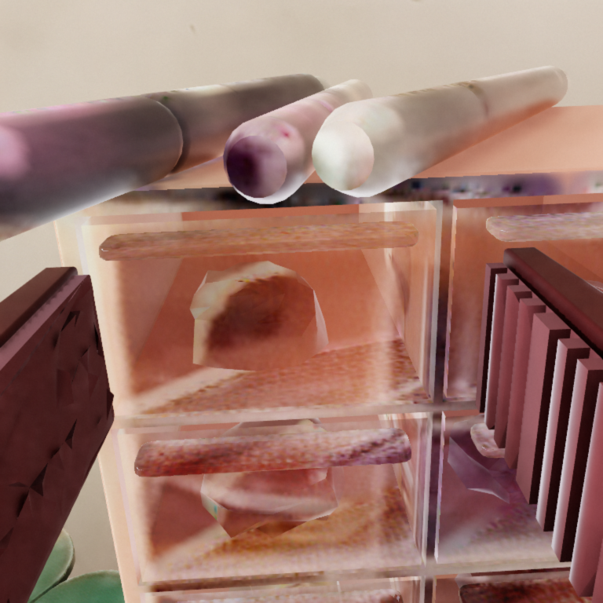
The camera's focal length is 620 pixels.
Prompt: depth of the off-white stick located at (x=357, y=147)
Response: 7.3 centimetres

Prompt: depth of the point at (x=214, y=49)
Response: 44.7 centimetres

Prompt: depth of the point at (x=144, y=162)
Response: 8.4 centimetres

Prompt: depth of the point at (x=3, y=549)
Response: 5.1 centimetres

